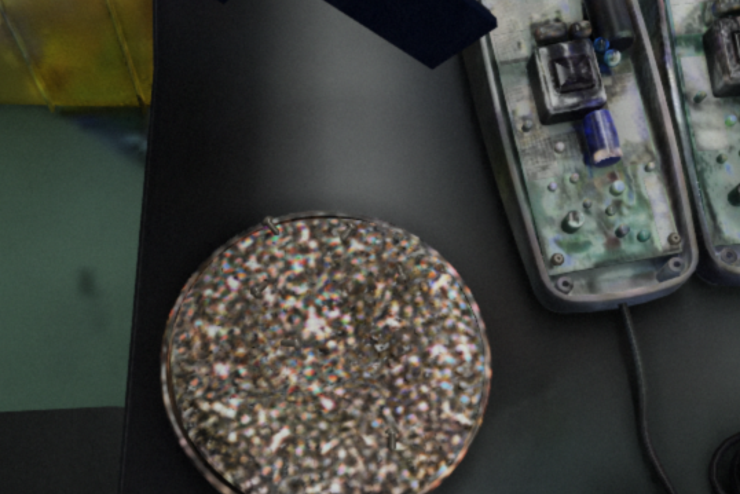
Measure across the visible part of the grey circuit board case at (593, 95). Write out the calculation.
True span ≈ 7.9 cm
Edges: (480, 125), (660, 78)
Span in the image = √((660 - 480)² + (125 - 78)²) = 186 px
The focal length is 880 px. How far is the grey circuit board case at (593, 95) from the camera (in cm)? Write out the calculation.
Depth = focal length · true span / span in the image = 880 · 7.9 / 186 = 37.4 cm
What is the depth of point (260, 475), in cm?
34.0
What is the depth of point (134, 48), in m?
1.180
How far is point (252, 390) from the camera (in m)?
0.357
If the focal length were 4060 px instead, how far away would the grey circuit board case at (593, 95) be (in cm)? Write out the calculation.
Depth = focal length · true span / span in the image = 4060 · 7.9 / 186 = 172.4 cm
